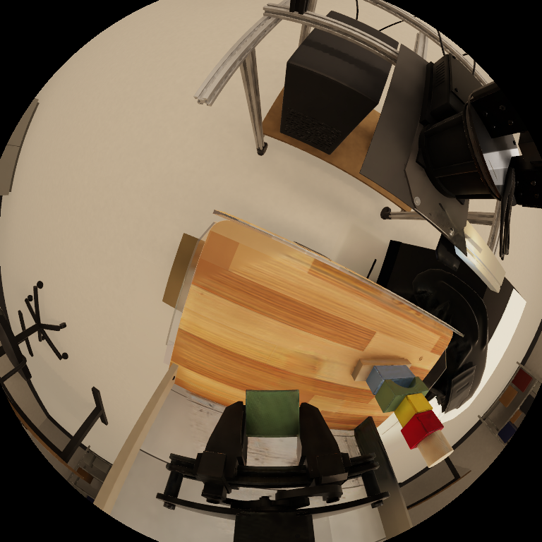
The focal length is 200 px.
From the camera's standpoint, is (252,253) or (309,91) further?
(309,91)

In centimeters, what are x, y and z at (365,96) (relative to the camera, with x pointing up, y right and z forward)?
(27.1, 14.6, 20.6)

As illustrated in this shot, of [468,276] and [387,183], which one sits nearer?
[387,183]

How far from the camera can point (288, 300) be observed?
8.21 inches

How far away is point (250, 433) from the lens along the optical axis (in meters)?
0.08

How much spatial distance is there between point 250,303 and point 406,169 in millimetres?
213

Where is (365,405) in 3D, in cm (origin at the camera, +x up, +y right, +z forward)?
(-22.0, 15.5, 25.4)

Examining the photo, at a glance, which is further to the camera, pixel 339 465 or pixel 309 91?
pixel 309 91

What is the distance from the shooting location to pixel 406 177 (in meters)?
0.15

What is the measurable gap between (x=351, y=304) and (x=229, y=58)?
0.35 meters

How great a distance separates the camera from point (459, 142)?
0.09 metres

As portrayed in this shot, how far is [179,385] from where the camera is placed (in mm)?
242

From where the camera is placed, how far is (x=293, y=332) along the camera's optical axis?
8.56 inches

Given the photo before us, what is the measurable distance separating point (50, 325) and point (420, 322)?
1.83m

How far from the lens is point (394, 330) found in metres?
0.22

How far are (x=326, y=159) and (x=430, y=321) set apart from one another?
488 millimetres

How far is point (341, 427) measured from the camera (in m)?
0.27
